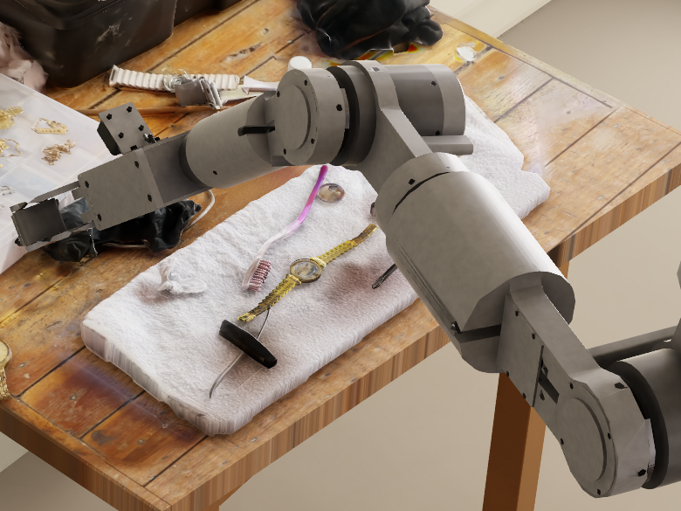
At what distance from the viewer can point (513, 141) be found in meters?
2.695

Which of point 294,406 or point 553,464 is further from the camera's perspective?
point 553,464

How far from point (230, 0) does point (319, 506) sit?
2.371 feet

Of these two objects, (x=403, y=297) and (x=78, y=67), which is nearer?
(x=403, y=297)

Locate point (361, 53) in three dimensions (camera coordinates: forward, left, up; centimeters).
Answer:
(276.5, -2.1, 20.4)

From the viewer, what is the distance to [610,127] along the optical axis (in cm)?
272.0

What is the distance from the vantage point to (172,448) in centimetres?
234.8

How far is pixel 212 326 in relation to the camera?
243.5 cm

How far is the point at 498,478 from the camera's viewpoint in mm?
3060

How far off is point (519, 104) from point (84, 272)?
50.2cm

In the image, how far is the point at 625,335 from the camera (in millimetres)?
3532

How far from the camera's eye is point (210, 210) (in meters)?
2.590

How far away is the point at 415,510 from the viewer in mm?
3276

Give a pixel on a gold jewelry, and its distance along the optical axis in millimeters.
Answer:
[4, 118], 2605 millimeters

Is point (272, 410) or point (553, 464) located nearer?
point (272, 410)

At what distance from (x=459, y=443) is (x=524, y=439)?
14.65 inches

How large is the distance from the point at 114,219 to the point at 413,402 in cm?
167.1

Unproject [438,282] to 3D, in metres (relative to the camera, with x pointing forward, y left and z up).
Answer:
(1.506, -0.054, -0.015)
